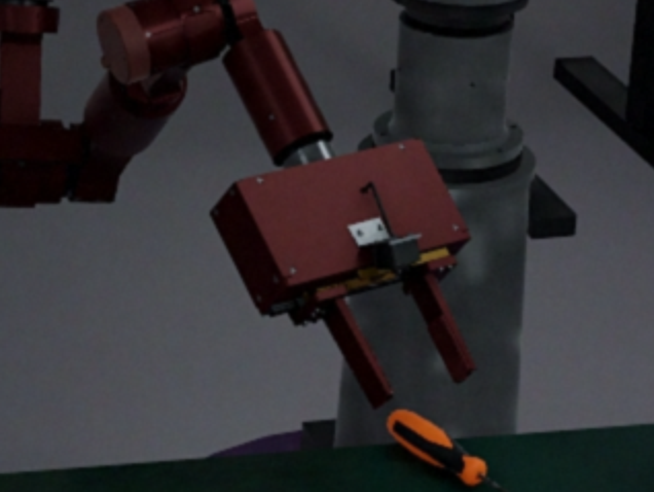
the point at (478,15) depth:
2.36 metres.
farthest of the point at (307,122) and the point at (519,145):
The point at (519,145).
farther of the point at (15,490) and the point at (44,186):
The point at (44,186).
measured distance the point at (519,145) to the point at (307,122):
0.58 metres.
